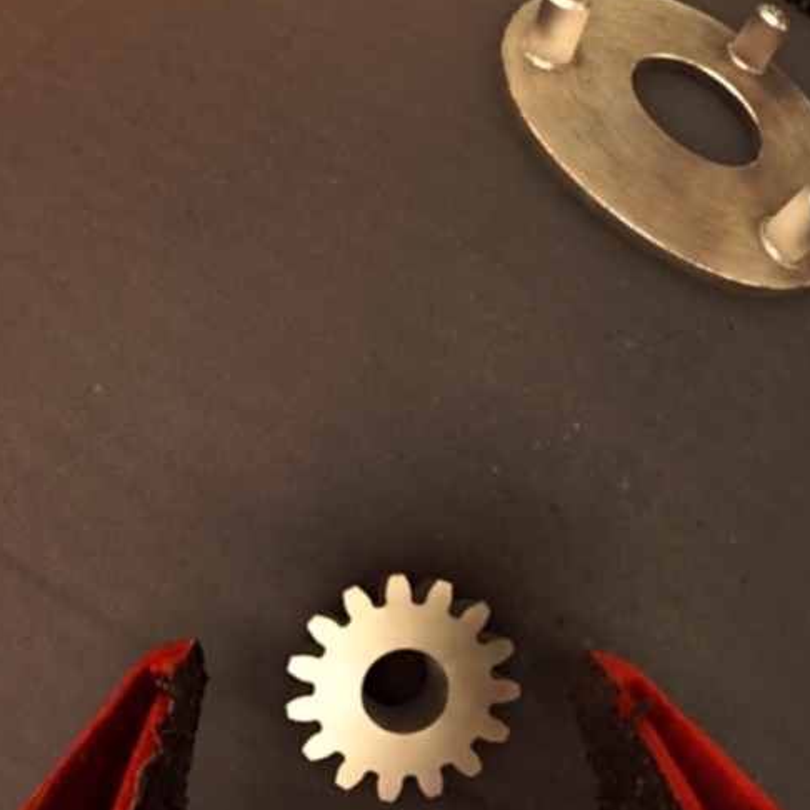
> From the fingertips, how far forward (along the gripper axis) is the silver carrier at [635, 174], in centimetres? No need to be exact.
8 cm
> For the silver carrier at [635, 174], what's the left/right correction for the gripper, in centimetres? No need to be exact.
7 cm to the right
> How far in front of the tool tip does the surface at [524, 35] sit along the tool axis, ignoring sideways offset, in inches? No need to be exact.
4 in
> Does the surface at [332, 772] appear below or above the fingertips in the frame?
Below
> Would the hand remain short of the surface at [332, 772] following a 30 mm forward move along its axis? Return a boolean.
False
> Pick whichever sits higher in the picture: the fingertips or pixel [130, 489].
Pixel [130, 489]
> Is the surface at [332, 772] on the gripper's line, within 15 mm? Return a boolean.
False
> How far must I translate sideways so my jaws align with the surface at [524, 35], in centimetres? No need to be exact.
5 cm to the right
